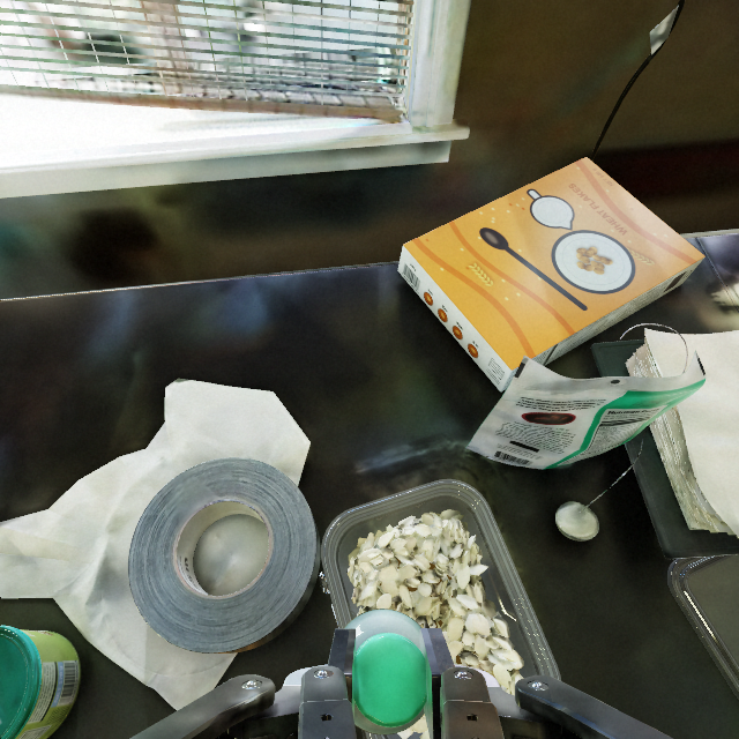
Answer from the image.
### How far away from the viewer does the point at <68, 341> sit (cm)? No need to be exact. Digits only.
58

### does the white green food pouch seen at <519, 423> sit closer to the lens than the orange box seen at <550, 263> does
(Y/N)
Y.

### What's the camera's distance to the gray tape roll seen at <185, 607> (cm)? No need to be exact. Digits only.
40

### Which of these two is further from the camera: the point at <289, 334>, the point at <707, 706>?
point at <289, 334>

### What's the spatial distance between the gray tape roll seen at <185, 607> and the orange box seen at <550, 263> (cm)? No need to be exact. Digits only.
49

